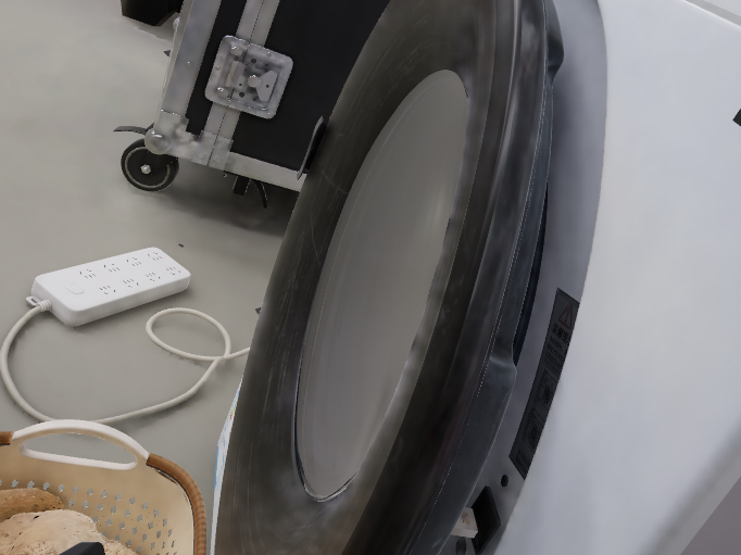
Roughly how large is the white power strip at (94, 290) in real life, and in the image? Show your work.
Actual size ~ 23.6 cm
Opposite edges: (32, 306), (185, 268)
Size in pixels = sqrt((185 - 32)**2 + (306 - 268)**2) = 158 px
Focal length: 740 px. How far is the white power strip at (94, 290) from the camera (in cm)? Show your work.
Depth = focal length * actual size / size in pixels = 740 * 23.6 / 158 = 110.5 cm
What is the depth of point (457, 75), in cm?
45.6
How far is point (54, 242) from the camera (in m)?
1.16
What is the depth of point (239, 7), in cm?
120.4
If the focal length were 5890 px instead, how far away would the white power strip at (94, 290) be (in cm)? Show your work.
Depth = focal length * actual size / size in pixels = 5890 * 23.6 / 158 = 879.8 cm
